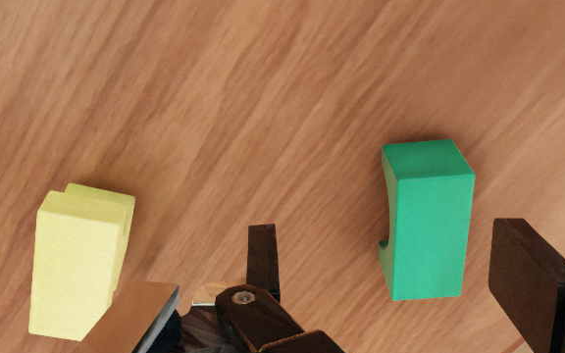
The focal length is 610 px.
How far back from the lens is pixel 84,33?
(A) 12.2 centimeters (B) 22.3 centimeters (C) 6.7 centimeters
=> B
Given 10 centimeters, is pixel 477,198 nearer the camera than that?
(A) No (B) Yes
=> A
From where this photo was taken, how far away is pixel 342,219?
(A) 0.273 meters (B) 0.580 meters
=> A
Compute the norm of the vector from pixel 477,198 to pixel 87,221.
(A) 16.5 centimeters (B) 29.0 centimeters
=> A
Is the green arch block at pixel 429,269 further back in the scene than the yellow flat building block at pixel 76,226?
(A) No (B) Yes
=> B
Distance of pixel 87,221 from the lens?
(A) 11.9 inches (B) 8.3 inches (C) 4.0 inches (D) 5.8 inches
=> B
